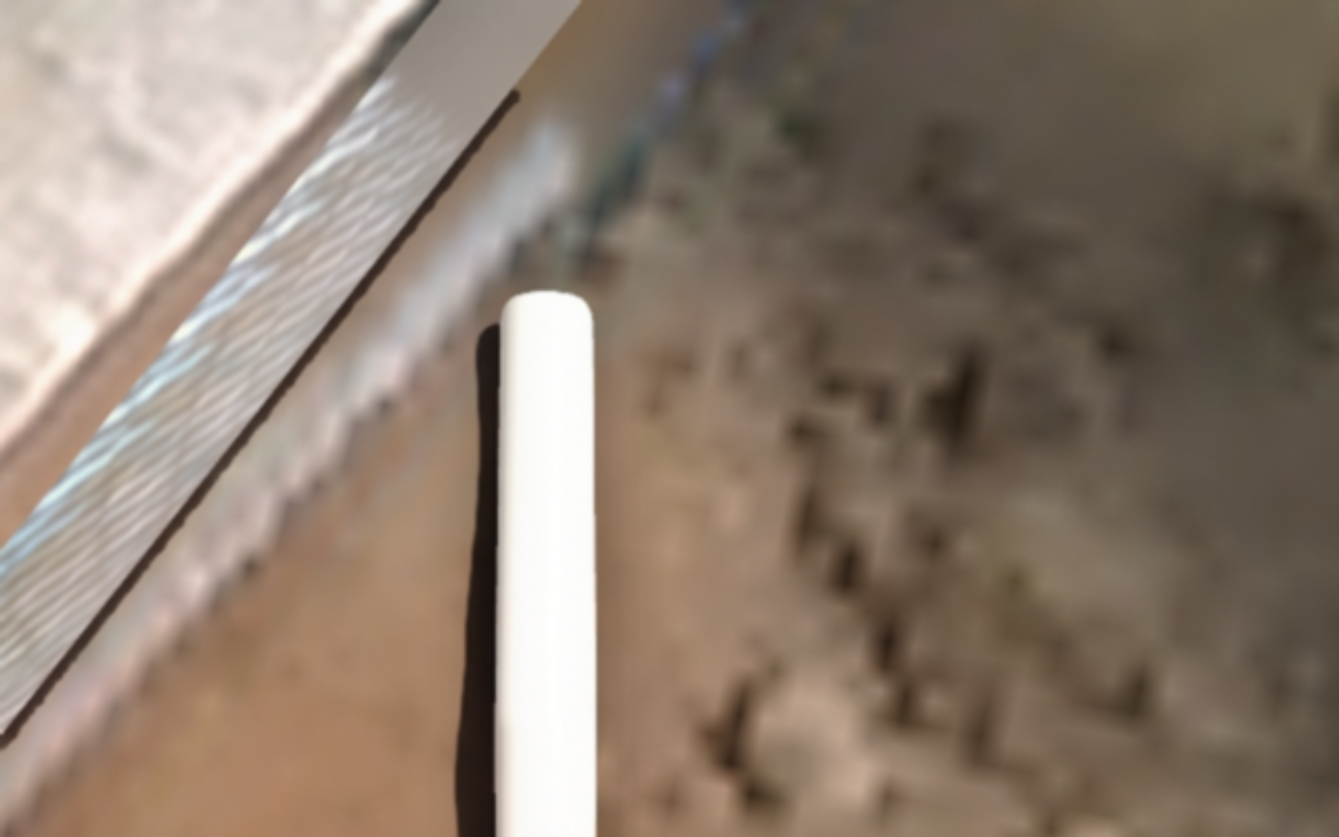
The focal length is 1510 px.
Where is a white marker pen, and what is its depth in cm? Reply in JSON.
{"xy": [538, 662], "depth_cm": 17.4}
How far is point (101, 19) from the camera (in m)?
0.125
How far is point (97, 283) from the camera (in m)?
0.122
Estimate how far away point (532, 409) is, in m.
0.181
